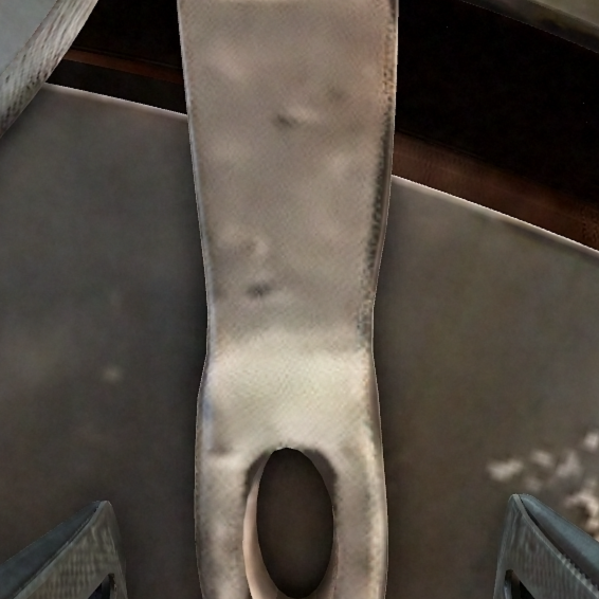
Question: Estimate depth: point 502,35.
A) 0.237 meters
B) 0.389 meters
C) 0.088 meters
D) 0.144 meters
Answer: A)

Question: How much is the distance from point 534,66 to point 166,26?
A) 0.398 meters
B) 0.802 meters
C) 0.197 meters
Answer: C)

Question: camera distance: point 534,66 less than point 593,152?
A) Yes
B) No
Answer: A)

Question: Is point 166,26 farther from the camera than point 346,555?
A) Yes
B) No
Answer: A)

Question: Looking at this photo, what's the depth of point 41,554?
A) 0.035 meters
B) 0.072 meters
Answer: B)

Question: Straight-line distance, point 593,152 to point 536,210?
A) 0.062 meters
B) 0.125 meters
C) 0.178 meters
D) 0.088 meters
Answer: A)

